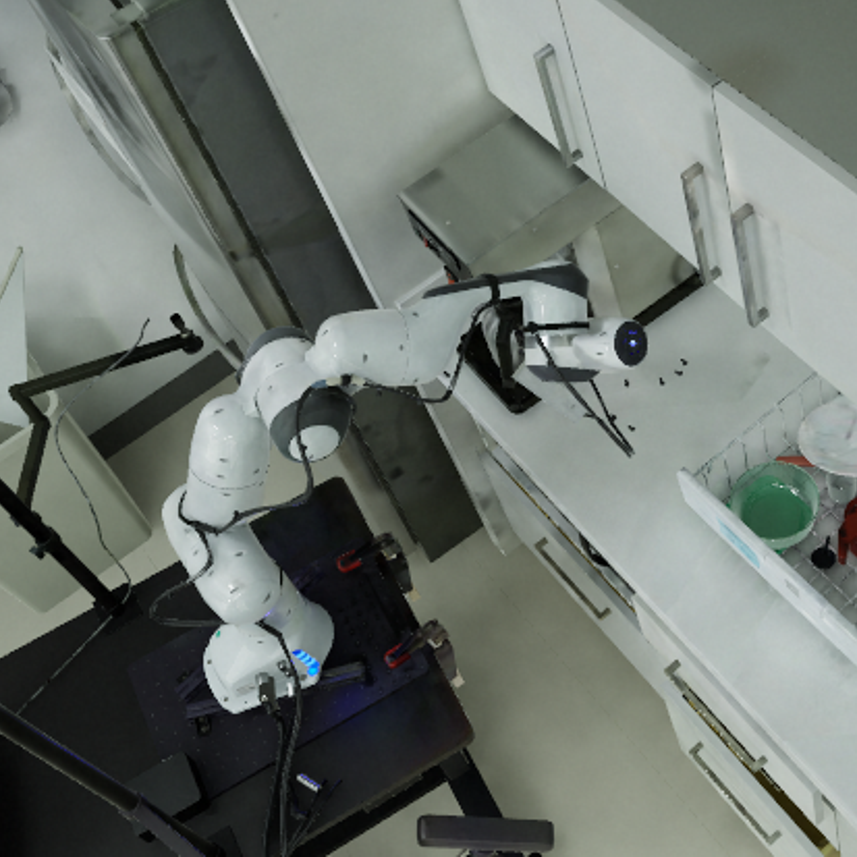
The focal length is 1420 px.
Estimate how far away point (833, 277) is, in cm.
177.7
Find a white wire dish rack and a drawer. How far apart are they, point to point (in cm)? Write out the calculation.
White wire dish rack: pixel (789, 577), depth: about 220.6 cm
Drawer: pixel (764, 748), depth: about 226.5 cm
Difference across the image: about 28.2 cm
Depth difference = 226.5 - 220.6 = 5.9 cm
Total distance = sqrt(difference across the image^2 + depth difference^2) = sqrt(28.2^2 + 5.9^2) = 28.8 cm
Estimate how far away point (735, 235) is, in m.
1.864
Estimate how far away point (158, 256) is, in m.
3.487
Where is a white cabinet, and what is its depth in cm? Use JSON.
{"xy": [837, 283], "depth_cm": 177.9}
